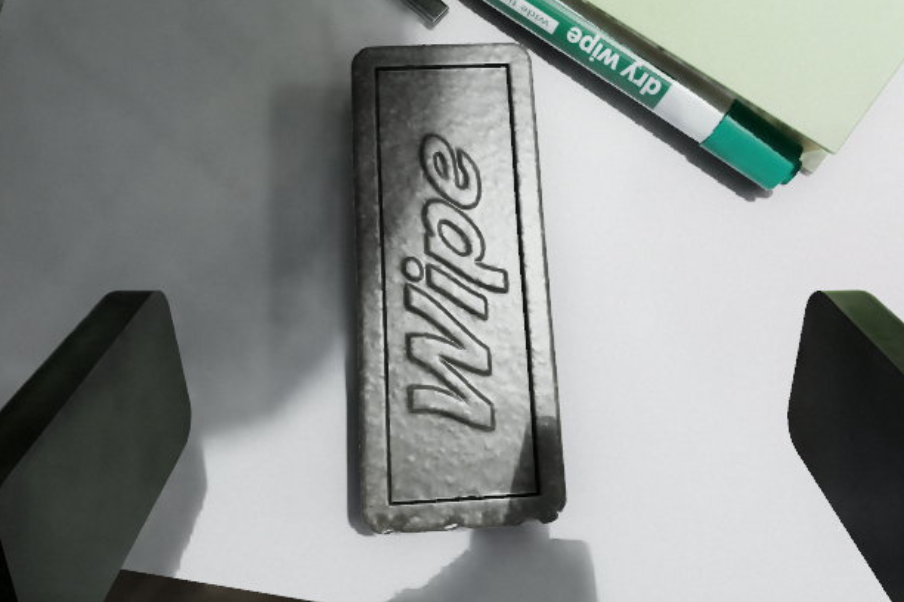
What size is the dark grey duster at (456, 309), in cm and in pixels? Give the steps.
Physical size ≈ 12.3 cm
Opposite edges: (447, 44), (464, 526)
Apparent size = √((464 - 447)² + (526 - 44)²) = 482 px
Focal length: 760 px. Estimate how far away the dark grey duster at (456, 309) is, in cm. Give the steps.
Distance = focal length × physical size / apparent size = 760 × 12.3 / 482 = 19.4 cm
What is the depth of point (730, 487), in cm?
21.4
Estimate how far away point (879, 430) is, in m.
0.077
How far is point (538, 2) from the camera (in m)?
0.227
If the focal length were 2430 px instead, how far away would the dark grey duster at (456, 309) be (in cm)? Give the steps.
Distance = focal length × physical size / apparent size = 2430 × 12.3 / 482 = 62.0 cm
